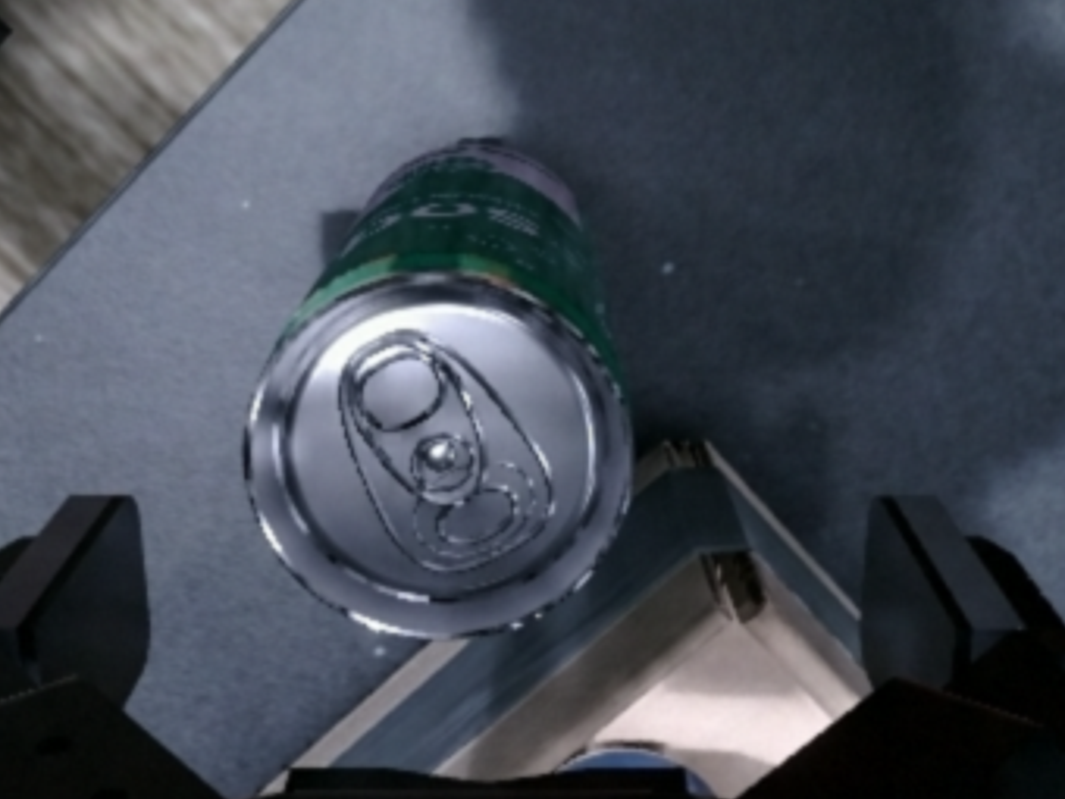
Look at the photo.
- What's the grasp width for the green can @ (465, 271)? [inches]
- 2.0 inches
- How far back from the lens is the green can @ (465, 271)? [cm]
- 18.9 centimeters
